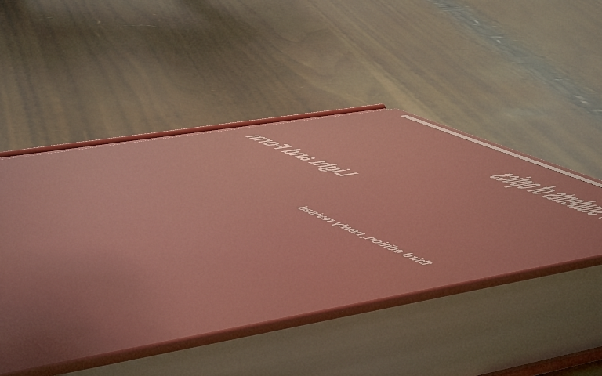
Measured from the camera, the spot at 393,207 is 0.510 meters away.
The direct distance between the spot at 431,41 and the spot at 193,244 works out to 0.464 meters.
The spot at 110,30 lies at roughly 0.910 meters from the camera.
